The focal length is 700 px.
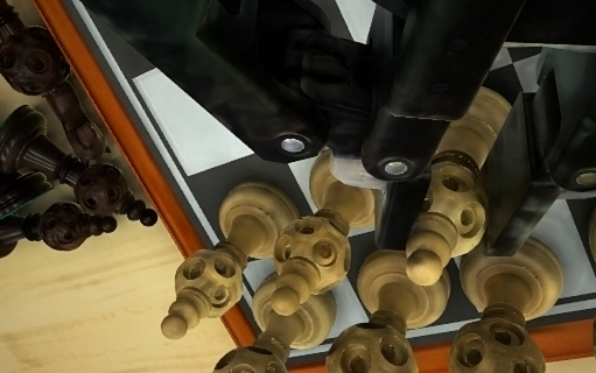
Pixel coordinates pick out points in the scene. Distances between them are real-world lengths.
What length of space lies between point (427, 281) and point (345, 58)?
0.05m

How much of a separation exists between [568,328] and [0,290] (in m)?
0.27

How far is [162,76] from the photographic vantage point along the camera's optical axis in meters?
0.24

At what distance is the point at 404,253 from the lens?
229 mm

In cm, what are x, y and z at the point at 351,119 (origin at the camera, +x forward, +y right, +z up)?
(11.8, 0.9, 1.1)

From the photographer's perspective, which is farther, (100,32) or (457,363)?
(100,32)

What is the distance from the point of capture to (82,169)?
11.06 inches

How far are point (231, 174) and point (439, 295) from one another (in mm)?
82

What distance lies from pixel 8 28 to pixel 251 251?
0.12m

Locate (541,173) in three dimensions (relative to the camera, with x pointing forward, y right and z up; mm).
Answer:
(130, 45, 2)

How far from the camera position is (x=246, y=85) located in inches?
4.02

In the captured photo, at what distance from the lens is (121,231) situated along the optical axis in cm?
30.8

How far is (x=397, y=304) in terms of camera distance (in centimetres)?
22.3

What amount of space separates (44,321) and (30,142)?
0.12m

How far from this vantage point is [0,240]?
12.12 inches

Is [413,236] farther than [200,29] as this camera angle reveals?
Yes

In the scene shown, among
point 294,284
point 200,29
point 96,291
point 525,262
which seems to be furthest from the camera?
point 96,291

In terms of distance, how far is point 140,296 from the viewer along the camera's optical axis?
32.4cm

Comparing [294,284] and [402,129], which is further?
[294,284]

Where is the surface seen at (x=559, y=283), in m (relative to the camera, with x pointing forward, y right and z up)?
(0.215, 0.080, -0.030)

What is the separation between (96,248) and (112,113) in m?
0.09

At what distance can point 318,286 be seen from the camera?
189 mm

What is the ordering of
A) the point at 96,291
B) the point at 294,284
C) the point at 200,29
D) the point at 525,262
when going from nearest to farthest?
1. the point at 200,29
2. the point at 294,284
3. the point at 525,262
4. the point at 96,291
